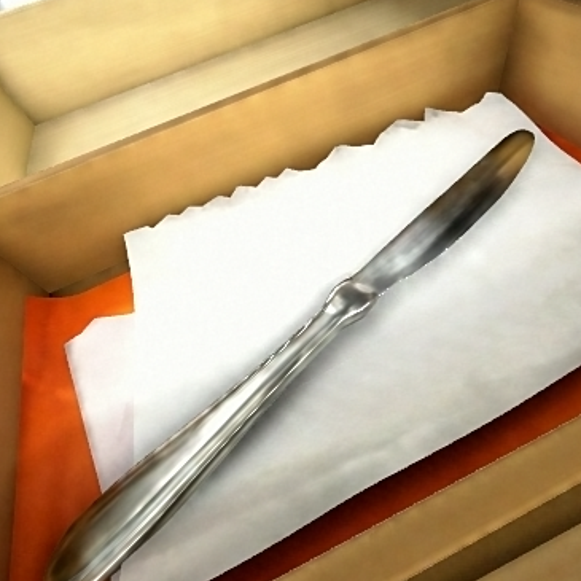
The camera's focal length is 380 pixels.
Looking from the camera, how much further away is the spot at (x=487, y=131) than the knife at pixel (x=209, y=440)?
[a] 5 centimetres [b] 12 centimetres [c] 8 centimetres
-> a
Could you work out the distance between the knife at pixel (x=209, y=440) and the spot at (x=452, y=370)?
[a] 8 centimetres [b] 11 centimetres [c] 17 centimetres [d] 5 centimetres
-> a
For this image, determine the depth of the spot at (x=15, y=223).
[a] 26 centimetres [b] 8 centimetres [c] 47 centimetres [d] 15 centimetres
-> d
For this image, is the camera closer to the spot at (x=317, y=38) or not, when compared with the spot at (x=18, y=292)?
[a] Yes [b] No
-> b
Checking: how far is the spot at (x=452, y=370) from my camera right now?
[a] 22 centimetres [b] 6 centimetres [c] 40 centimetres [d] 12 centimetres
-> d
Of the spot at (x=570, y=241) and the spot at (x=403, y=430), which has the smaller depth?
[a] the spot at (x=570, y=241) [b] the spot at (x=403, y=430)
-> b
